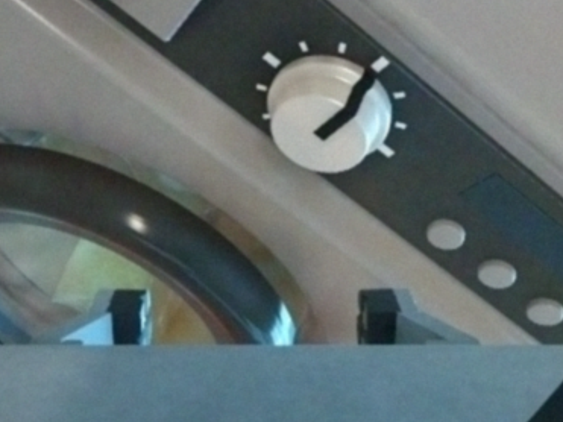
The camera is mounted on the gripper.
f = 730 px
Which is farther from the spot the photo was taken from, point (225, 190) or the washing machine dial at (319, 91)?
point (225, 190)

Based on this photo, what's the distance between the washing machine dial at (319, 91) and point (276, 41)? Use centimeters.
about 2.8 cm

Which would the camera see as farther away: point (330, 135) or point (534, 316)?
point (534, 316)

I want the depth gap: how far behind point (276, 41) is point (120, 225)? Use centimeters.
about 5.1 cm

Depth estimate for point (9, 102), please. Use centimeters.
about 32.7 cm

